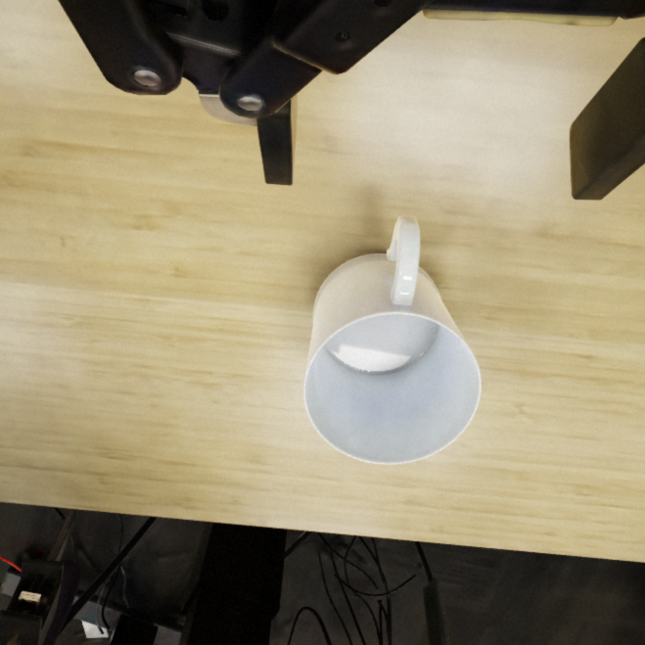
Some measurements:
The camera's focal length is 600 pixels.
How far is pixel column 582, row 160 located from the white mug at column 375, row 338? Around 174 mm.
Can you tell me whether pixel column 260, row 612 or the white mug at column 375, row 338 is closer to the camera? The white mug at column 375, row 338.
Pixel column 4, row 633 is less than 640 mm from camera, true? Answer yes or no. Yes.
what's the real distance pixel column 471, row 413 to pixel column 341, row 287 Around 81 mm.
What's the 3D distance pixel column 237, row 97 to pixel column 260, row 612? Around 528 mm.
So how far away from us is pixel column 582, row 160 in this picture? Around 151 mm.
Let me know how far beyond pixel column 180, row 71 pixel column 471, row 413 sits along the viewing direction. Around 144 mm.
